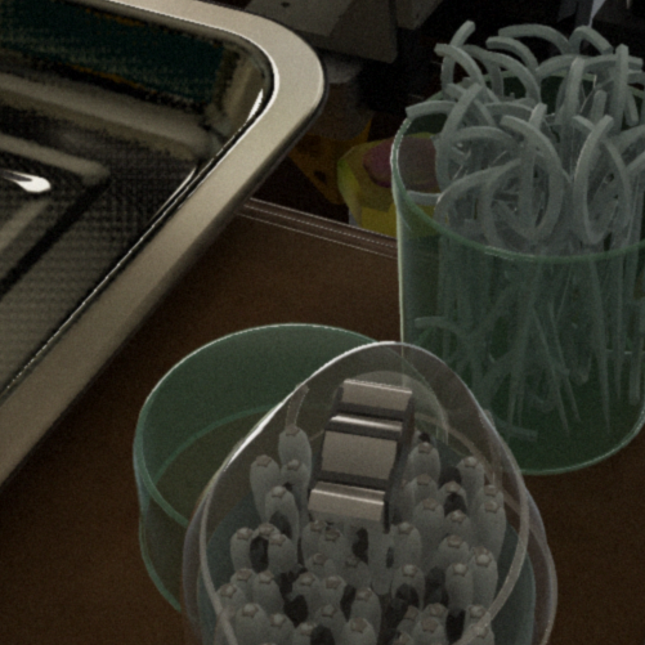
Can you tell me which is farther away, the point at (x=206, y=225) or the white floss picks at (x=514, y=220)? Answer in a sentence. Measured from the camera, the farther of the point at (x=206, y=225) and the white floss picks at (x=514, y=220) is the point at (x=206, y=225).
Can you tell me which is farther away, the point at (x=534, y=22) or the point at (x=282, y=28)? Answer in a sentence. Measured from the camera, the farther of the point at (x=534, y=22) and the point at (x=282, y=28) is the point at (x=534, y=22).
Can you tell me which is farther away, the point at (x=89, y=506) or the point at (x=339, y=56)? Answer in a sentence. Measured from the camera, the farther of the point at (x=89, y=506) and the point at (x=339, y=56) is the point at (x=339, y=56).
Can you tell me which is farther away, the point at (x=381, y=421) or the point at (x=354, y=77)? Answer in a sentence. Measured from the camera, the farther of the point at (x=381, y=421) and the point at (x=354, y=77) is the point at (x=354, y=77).
